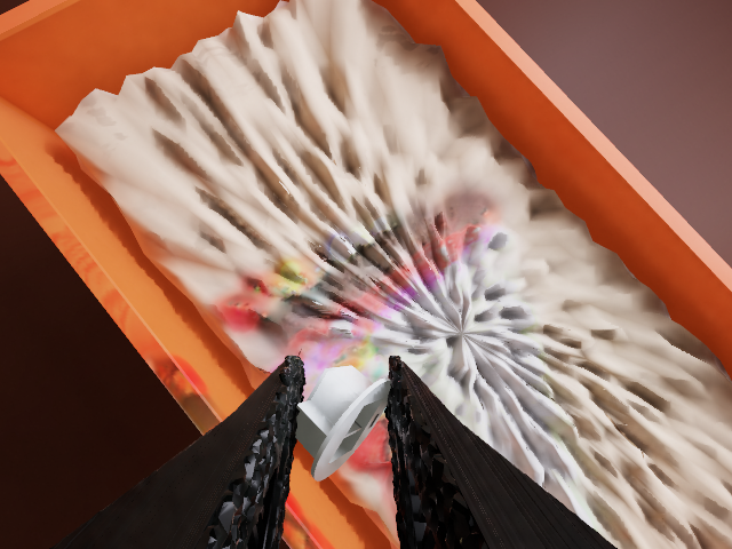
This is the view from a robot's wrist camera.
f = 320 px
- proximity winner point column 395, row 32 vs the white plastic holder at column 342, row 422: white plastic holder at column 342, row 422
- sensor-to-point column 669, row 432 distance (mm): 255
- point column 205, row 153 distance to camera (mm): 248
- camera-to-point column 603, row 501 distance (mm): 242
